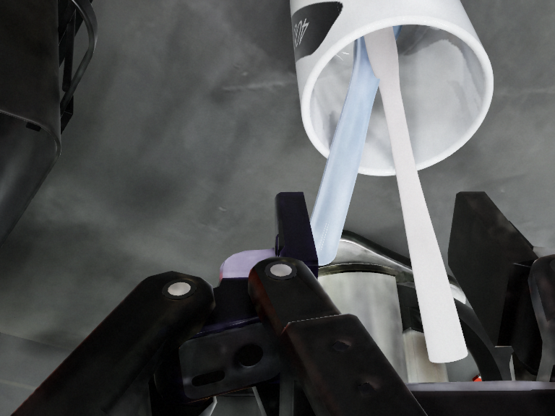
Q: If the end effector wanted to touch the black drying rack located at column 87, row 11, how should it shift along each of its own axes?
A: left by 9.0 cm, up by 3.9 cm and forward by 9.8 cm
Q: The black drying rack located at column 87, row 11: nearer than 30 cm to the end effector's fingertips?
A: yes
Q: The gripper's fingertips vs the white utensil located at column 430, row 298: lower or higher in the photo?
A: higher
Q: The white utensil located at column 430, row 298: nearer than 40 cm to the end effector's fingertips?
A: yes
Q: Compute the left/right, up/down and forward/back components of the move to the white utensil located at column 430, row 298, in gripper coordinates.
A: right by 5.2 cm, down by 9.7 cm and forward by 11.3 cm
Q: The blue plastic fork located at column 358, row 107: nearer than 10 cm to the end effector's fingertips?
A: no
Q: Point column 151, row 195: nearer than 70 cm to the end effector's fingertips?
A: yes
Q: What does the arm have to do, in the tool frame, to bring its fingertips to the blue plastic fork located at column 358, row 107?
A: right by 2.1 cm, down by 1.7 cm and forward by 16.4 cm
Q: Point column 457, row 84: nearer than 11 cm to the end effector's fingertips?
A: no
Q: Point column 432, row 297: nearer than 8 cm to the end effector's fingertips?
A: no
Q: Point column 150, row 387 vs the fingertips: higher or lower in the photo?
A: lower
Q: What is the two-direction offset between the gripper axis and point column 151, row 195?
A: left by 10.5 cm and down by 11.7 cm
